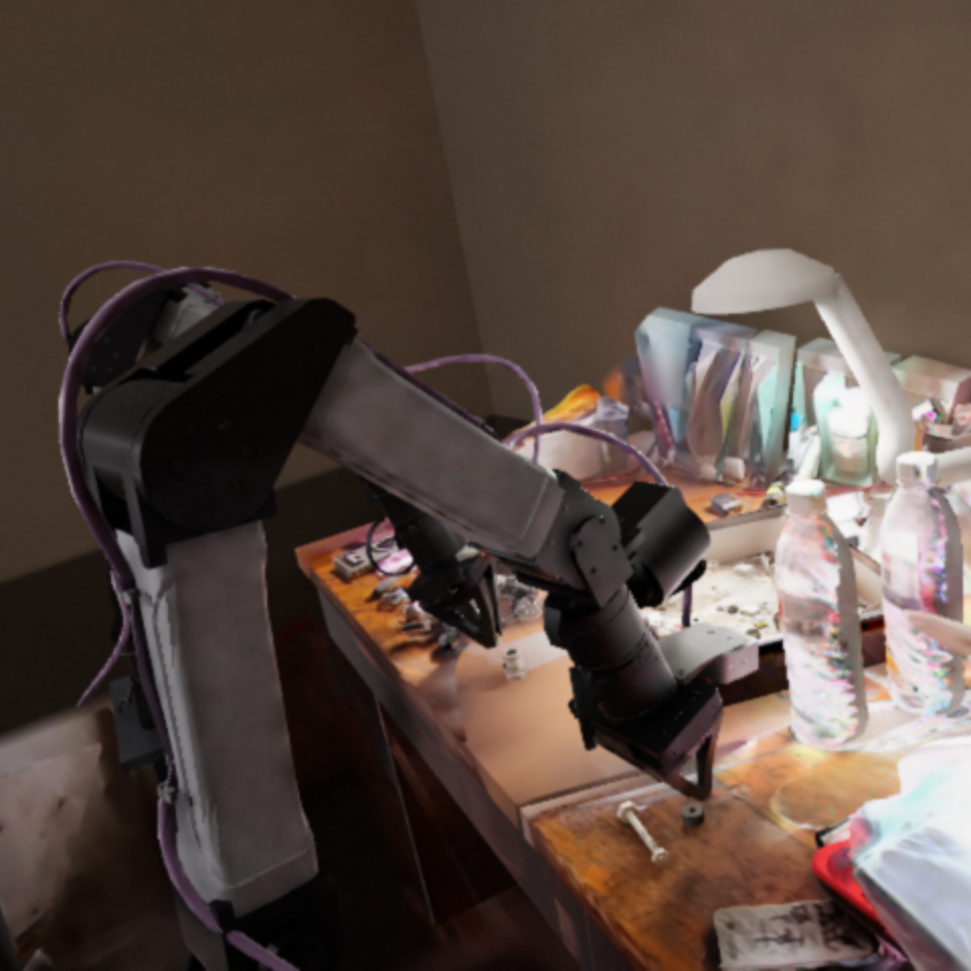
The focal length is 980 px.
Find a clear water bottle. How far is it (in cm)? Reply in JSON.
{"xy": [832, 595], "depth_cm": 76.6}
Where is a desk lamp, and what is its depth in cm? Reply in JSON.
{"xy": [783, 268], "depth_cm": 89.3}
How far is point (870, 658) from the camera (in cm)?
91.7
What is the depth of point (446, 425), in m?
0.530
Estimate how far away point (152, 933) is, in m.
1.891
